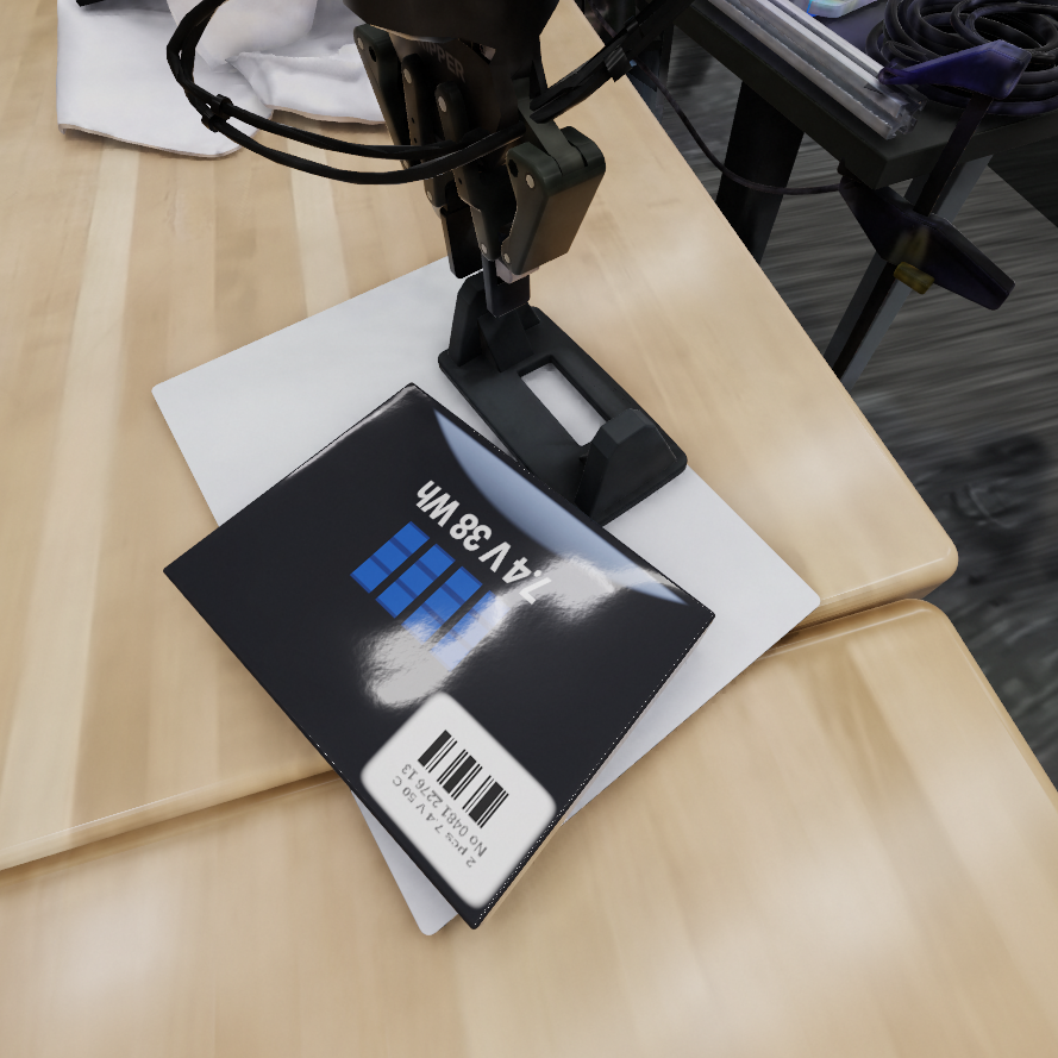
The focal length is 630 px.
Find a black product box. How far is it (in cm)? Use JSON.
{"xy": [494, 683], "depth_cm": 22.2}
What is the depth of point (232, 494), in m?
0.306
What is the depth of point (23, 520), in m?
0.302
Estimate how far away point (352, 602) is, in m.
0.237
